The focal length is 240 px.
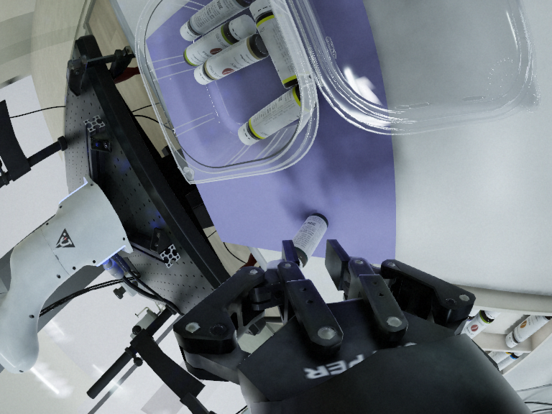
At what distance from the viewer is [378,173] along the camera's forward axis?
0.191 m

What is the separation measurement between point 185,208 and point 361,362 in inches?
16.57

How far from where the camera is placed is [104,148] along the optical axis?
0.319m

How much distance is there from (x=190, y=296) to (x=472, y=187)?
0.522 metres

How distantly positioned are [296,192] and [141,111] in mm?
1748

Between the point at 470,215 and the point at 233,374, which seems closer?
the point at 233,374

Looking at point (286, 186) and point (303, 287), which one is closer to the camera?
point (303, 287)

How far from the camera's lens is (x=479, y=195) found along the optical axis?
0.149m

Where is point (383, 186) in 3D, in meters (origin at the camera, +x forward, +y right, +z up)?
(0.194, 0.094, 0.018)

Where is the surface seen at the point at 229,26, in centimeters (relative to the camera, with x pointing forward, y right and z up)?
(15.6, -3.8, 14.9)

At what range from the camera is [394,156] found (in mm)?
178

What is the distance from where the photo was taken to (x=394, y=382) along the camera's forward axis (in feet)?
0.104

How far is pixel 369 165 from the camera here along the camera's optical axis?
19.1 centimetres

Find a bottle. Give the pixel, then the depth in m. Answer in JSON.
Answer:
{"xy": [257, 128], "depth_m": 0.198}

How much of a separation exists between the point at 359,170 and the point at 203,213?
0.709 metres

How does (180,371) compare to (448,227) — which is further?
(180,371)

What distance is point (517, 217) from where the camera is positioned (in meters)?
0.134

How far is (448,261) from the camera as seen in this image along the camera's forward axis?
0.641 ft
